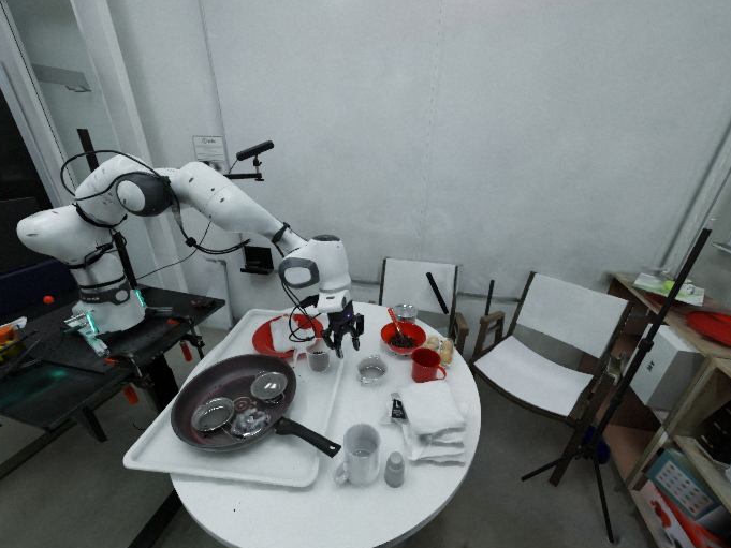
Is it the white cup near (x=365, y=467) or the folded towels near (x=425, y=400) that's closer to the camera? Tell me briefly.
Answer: Should be the white cup.
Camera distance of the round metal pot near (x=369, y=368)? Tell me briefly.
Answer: About 96 centimetres.
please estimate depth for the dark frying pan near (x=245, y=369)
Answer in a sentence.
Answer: The camera is 93 centimetres from the dark frying pan near (x=245, y=369).
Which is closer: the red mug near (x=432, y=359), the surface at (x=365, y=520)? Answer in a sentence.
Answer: The surface at (x=365, y=520) is nearer.
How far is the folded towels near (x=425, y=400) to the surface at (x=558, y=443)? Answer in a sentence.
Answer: It's about 123 centimetres.
